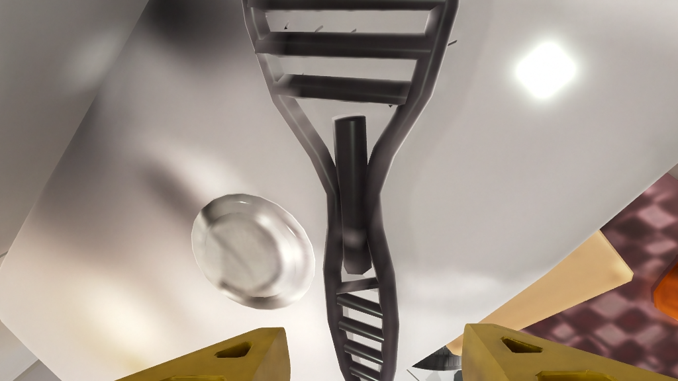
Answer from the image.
Q1. What's the extra depth of the surface at (663, 214) beyond the surface at (297, 205)? Reply in plain English.
A1. by 0.285 m

Q2. distance camera the clear round disc at (255, 248)
Reply in plain English.
A2. Maybe 0.169 m.

Q3. The surface at (80, 183) and the surface at (34, 336): which one is nearer to the camera? Reply in plain English.
A3. Should be the surface at (80, 183).

Q4. What's the straight distance from the surface at (80, 183) over to the clear round disc at (255, 248)? Reply in plain English.
A4. 0.084 m or so.

Q5. what is distance between the surface at (663, 214) and the surface at (98, 250)
Reply in plain English.
A5. Approximately 0.503 m.

